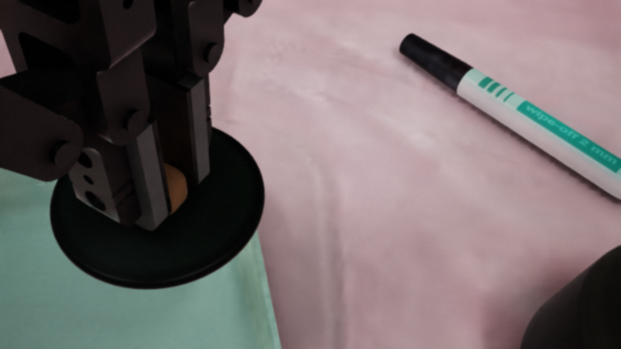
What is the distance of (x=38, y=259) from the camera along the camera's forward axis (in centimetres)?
26.0

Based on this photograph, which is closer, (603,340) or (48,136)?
(48,136)

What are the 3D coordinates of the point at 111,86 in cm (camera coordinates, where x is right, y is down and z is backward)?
(-3.8, -1.7, -12.1)

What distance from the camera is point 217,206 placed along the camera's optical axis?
0.18 meters

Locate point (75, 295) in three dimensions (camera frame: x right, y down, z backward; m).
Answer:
(-0.092, 0.048, -0.251)

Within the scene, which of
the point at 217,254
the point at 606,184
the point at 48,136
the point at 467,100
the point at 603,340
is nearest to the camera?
the point at 48,136

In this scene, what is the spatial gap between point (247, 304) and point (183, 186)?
0.302ft

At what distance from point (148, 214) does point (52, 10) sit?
6.2cm

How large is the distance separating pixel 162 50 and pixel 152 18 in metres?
0.03

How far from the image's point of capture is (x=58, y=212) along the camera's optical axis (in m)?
0.18

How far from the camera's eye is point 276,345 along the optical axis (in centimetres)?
22.9

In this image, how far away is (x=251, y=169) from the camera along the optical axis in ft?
0.62

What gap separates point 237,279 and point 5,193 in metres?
0.10

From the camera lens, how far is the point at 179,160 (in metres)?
0.17

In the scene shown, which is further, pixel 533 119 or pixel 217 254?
pixel 533 119

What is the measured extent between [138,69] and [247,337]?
0.472 feet

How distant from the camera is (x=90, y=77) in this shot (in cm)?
11.7

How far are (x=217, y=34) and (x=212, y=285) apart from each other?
13.6 cm

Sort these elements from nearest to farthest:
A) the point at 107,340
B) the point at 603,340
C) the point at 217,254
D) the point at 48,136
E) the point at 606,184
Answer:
1. the point at 48,136
2. the point at 217,254
3. the point at 603,340
4. the point at 107,340
5. the point at 606,184

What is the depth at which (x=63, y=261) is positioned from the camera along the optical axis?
261mm

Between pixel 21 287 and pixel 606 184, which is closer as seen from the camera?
pixel 21 287

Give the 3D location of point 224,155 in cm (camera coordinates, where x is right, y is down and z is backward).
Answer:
(-2.6, -0.6, -19.1)

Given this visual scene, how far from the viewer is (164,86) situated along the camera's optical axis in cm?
15.1
